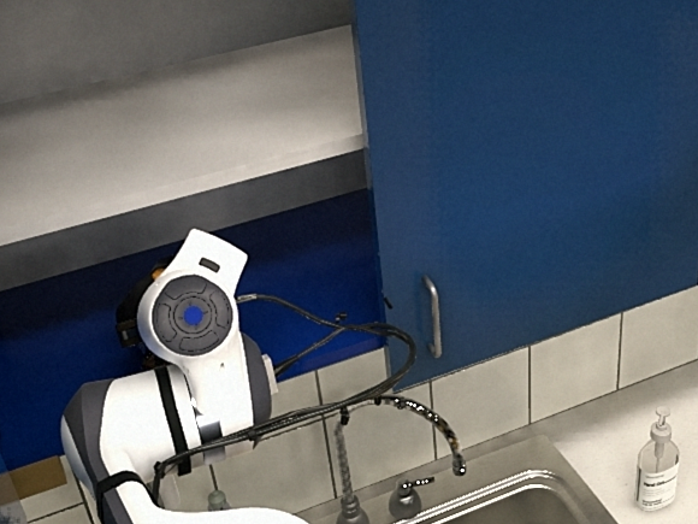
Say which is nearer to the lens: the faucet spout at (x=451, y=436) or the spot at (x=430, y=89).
The spot at (x=430, y=89).
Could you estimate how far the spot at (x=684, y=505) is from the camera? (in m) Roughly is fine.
1.7m.
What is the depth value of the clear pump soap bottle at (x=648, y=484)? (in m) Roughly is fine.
1.7m.
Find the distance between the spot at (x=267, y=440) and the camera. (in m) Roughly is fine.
1.7m.
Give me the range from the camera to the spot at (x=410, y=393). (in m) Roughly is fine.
1.8m.
